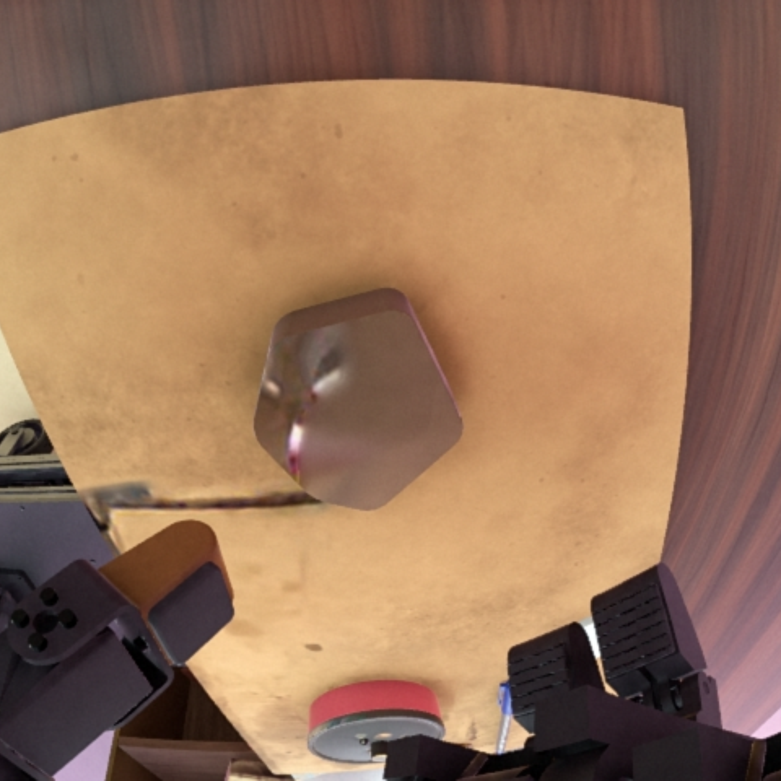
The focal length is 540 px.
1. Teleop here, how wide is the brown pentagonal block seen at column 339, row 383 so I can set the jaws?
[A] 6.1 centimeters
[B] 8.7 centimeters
[A]
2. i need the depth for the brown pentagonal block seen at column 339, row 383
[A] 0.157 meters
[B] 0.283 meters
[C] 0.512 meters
[A]
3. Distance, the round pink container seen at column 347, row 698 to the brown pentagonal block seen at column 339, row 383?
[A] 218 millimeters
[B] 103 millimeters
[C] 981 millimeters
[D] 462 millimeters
[A]
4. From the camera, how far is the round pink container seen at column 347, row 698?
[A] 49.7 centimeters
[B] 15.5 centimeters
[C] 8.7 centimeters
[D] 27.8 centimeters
[D]
